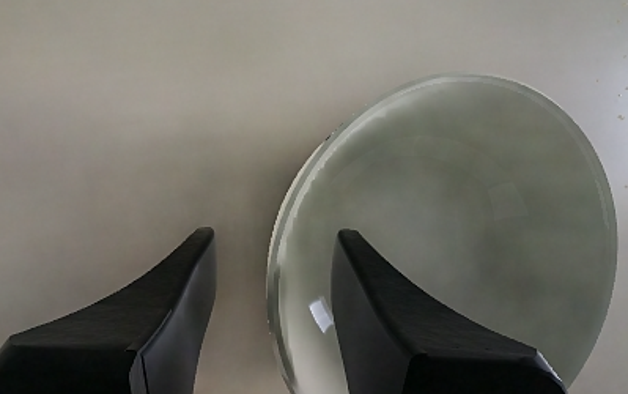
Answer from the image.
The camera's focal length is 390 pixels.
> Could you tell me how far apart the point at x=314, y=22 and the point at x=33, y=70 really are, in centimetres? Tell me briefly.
Measured point to point, the point at x=314, y=22 and the point at x=33, y=70 are 10.1 cm apart.
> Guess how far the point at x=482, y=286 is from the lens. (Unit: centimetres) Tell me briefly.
The point at x=482, y=286 appears at a camera distance of 17.2 cm.
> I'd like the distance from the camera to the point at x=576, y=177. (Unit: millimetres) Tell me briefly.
From the viewpoint of this photo, the point at x=576, y=177 is 141 mm away.
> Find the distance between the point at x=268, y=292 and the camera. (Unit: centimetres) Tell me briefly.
The z-distance from the camera to the point at x=268, y=292 is 10.1 cm.
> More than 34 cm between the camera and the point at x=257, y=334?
no
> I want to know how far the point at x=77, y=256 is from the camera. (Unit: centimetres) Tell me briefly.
The range from the camera to the point at x=77, y=256 is 13.3 cm.
